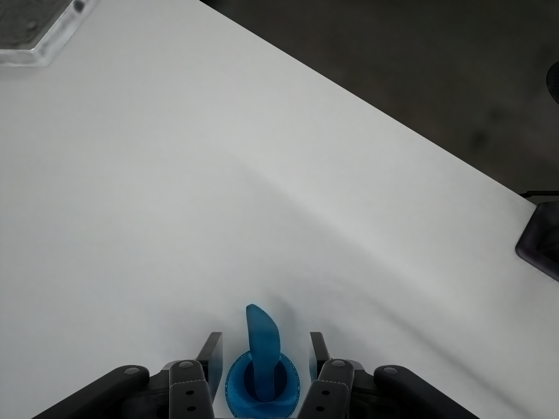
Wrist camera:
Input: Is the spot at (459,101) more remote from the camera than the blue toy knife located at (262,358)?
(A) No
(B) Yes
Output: (B)
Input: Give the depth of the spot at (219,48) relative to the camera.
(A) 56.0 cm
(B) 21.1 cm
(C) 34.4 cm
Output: (C)
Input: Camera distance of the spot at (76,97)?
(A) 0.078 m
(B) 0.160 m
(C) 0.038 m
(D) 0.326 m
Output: (D)
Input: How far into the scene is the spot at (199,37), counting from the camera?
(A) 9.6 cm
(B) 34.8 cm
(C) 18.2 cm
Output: (B)
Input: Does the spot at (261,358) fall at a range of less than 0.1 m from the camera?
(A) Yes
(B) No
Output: (B)
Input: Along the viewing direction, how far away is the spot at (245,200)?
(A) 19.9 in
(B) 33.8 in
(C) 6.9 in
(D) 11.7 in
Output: (D)
